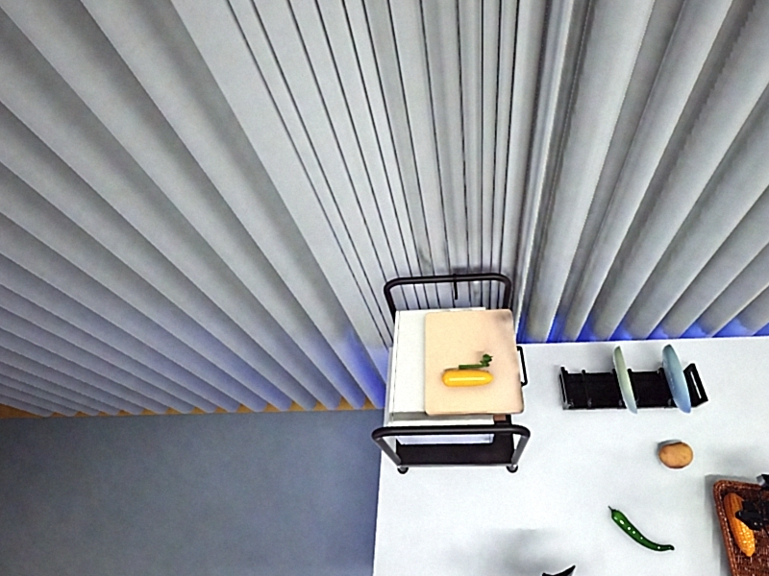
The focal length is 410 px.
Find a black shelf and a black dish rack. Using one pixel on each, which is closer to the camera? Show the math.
Black shelf: at (404, 456), depth: about 113.0 cm
Black dish rack: at (595, 397), depth: about 125.8 cm
Comparison: 113.0 < 125.8
Closer to the camera: black shelf
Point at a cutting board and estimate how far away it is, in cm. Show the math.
Position in the image: (449, 330)
Opposite edges: (476, 310), (476, 414)
Span in pixels = 414 - 310 = 104 px
True span: about 27.3 cm
Depth = focal length * true span / span in pixels = 410 * 27.3 / 104 = 107.6 cm
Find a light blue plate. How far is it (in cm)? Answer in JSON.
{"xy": [678, 391], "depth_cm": 109.9}
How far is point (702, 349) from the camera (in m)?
1.32
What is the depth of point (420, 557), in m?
1.08
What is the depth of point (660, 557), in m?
1.03
